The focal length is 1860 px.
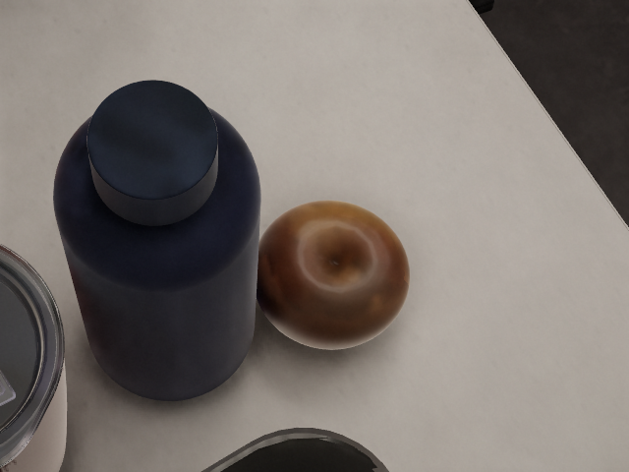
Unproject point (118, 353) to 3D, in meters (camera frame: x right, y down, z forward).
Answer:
(-0.078, 0.047, 0.743)

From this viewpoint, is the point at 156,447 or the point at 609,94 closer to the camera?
the point at 156,447

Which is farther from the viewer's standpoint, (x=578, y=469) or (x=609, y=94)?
(x=609, y=94)

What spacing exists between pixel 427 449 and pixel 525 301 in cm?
8.1

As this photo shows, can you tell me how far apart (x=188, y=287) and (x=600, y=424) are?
0.801ft

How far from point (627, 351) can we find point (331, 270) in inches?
5.74

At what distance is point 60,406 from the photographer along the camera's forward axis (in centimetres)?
69.6

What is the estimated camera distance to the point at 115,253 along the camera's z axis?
0.631 meters

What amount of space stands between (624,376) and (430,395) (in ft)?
0.284

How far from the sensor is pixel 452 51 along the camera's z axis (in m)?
0.865

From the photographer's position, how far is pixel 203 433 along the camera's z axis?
801 mm

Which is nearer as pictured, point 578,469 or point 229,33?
point 578,469

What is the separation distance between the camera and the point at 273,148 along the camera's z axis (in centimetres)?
84.5

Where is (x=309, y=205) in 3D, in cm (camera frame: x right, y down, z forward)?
(-0.2, -1.3, 78.6)

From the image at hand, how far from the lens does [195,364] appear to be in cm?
74.8

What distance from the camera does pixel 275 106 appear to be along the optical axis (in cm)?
85.2

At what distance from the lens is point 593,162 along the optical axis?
1.791 meters
